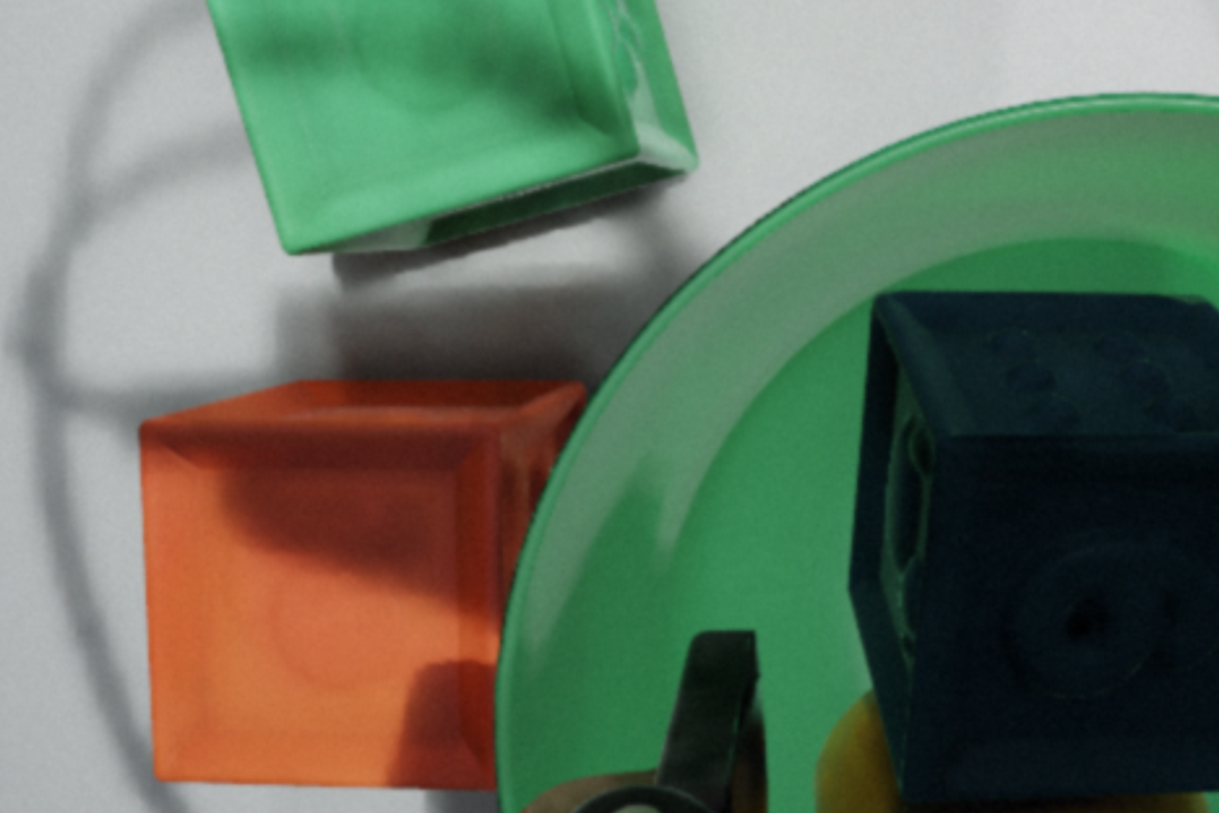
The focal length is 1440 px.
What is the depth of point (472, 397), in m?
0.253
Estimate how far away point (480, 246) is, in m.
0.256
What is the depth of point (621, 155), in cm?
19.8
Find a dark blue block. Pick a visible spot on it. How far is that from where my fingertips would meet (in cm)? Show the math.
Where the fingertips would meet: at (1132, 646), depth ≈ 16.8 cm
Dark blue block: at (1155, 584), depth ≈ 18.5 cm
Forward = object depth - fingertip depth = 18.5 - 16.8 = 1.7 cm
Right of the fingertips ≈ 0.7 cm
Down from the fingertips ≈ -0.5 cm
Straight-line distance = sqrt(forward^2 + right^2 + down^2) = sqrt(1.7^2 + 0.7^2 + (-0.5)^2) = 1.9 cm
